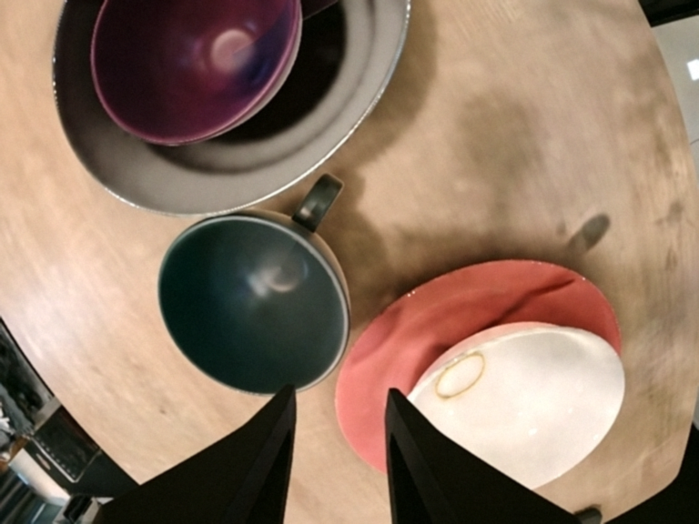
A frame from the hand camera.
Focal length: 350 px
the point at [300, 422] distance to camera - 10.7 inches.
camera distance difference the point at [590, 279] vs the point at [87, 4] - 3.8 inches.
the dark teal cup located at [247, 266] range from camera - 8.6 inches.
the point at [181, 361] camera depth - 10.3 inches.
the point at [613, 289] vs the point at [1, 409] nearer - The point at [613, 289].
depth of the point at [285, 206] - 8.3 inches.
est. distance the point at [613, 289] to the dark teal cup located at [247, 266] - 10.3 inches.
